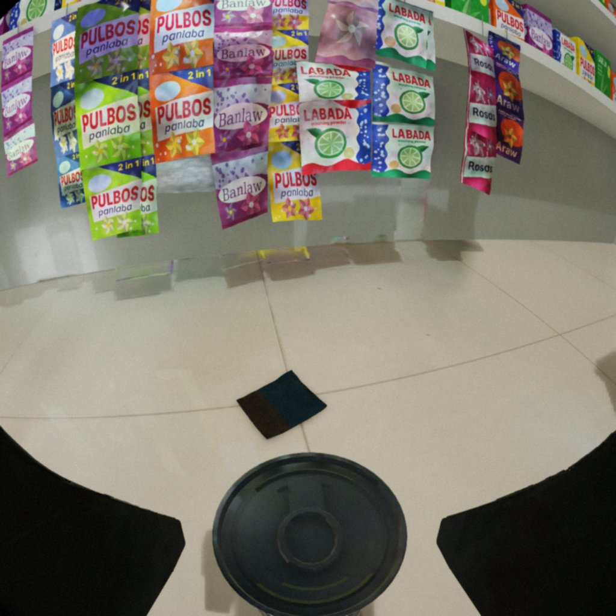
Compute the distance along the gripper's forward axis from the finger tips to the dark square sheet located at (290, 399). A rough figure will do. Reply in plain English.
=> Projected onto the approach axis, the distance from the fingertips to the dark square sheet located at (290, 399) comes to 33 centimeters.
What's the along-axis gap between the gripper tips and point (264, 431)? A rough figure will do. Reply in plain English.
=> In the pointing direction, the distance still to close between the jaws and point (264, 431) is 29 centimeters.
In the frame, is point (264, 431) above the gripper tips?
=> Yes.
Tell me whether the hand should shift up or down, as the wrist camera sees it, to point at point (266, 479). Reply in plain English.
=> Per the wrist feed, pointing the jaws at point (266, 479) needs a move up.
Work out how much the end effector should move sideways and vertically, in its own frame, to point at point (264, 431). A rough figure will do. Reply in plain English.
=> The alignment correction needed for point (264, 431) in the gripper's frame is 5 centimeters left and 8 centimeters down.
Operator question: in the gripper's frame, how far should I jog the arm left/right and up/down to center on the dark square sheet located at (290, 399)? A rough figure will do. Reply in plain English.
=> To line the gripper up with the dark square sheet located at (290, 399) in its own frame, it should move 2 centimeters left and 5 centimeters down.
